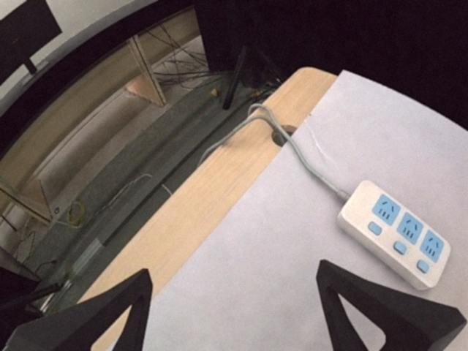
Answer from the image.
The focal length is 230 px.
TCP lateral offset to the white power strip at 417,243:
23.1 centimeters right
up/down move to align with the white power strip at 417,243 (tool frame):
6.5 centimeters down
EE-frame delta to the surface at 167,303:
8.4 centimeters left, 15.7 centimeters down, 10.6 centimeters forward
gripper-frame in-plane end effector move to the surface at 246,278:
1.8 centimeters right, 12.2 centimeters down
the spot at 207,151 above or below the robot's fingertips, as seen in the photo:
above
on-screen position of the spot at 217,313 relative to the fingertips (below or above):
below
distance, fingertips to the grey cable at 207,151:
34.5 centimeters
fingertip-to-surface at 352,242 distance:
22.1 centimeters
